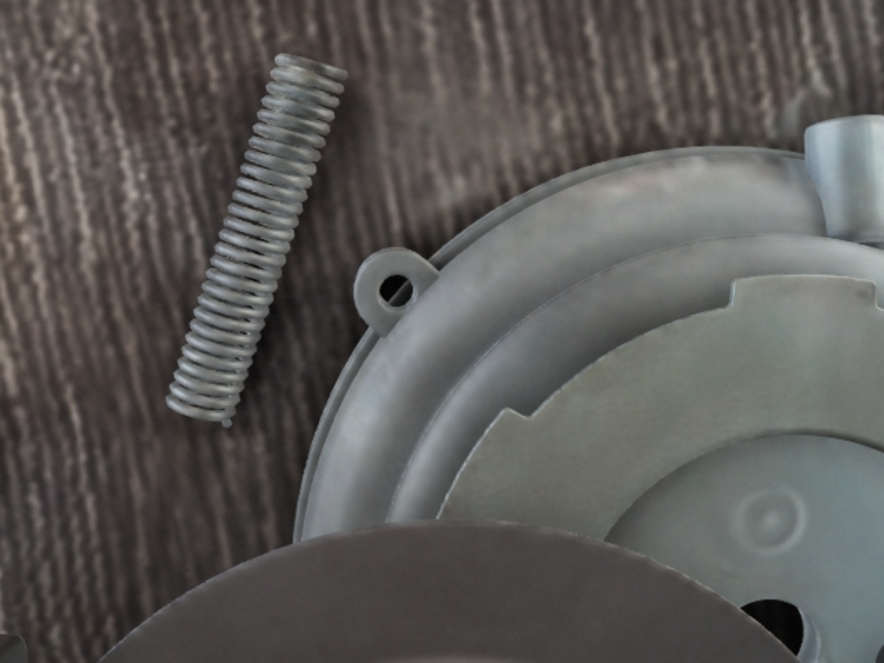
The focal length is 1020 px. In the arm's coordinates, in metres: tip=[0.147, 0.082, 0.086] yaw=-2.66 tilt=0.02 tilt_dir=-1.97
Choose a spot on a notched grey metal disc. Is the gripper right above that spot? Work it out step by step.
Notched grey metal disc: at (640, 397)
Where the gripper would land: (409, 523)
Error right in the image ≈ 0.031 m
Error up in the image ≈ 0.021 m
Image right, in the arm's axes = (cos(yaw), sin(yaw)) = (cos(-2.66), sin(-2.66)) = (-0.886, -0.463)
Image up, in the arm's axes = (-sin(yaw), cos(yaw)) = (0.463, -0.886)
Move = error right × image right + error up × image up = 0.031 × (-0.886, -0.463) + 0.021 × (0.463, -0.886) = (-0.018, -0.033) m
Target = tip + move = (0.147, 0.082) + (-0.018, -0.033) = (0.129, 0.049) m
Distance to move = √((-0.018)² + (-0.033)²) = 0.038 m
Lined up (within 0.02 m)? 0.038 ≥ 0.02, so no
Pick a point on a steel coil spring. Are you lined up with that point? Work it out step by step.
Steel coil spring: at (297, 140)
Where the gripper would land: (409, 523)
Error right in the image ≈ -0.017 m
Error up in the image ≈ 0.055 m
Image right, in the arm's axes = (cos(yaw), sin(yaw)) = (cos(-2.66), sin(-2.66)) = (-0.886, -0.463)
Image up, in the arm's axes = (-sin(yaw), cos(yaw)) = (0.463, -0.886)
Move = error right × image right + error up × image up = -0.017 × (-0.886, -0.463) + 0.055 × (0.463, -0.886) = (0.041, -0.041) m
Target = tip + move = (0.147, 0.082) + (0.041, -0.041) = (0.188, 0.041) m
Distance to move = √(0.041² + (-0.041)²) = 0.058 m
Lined up (within 0.02 m)? 0.058 ≥ 0.02, so no
